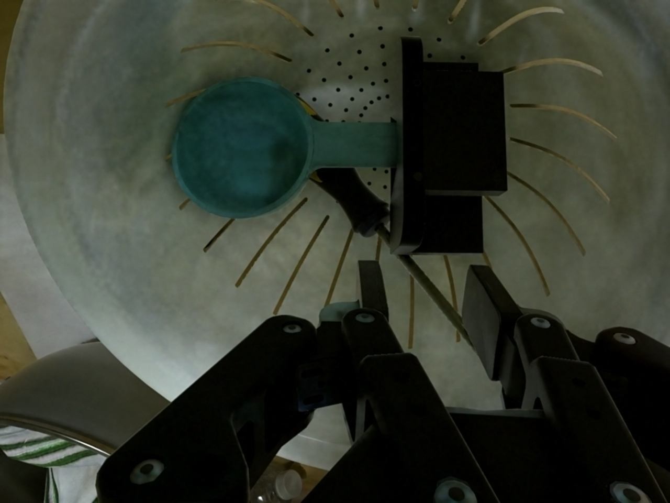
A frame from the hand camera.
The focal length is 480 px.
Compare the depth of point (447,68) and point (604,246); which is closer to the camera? Point (604,246)
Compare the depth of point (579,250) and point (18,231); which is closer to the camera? Point (579,250)
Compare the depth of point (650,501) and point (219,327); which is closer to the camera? Point (650,501)
